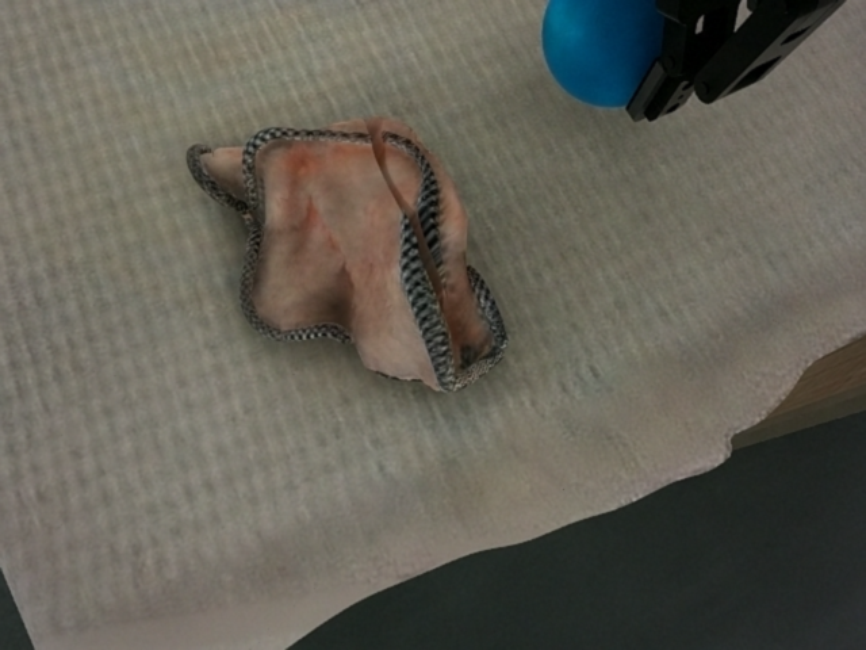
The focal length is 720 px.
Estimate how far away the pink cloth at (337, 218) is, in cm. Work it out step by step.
Real size ≈ 10.6 cm
Opposite edges: (304, 128), (398, 380)
Apparent size = √((398 - 304)² + (380 - 128)²) = 269 px
Depth = focal length · real size / apparent size = 720 · 10.6 / 269 = 28.4 cm
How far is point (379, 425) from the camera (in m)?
0.314
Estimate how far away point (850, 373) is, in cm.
79.1
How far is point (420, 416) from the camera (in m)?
0.317
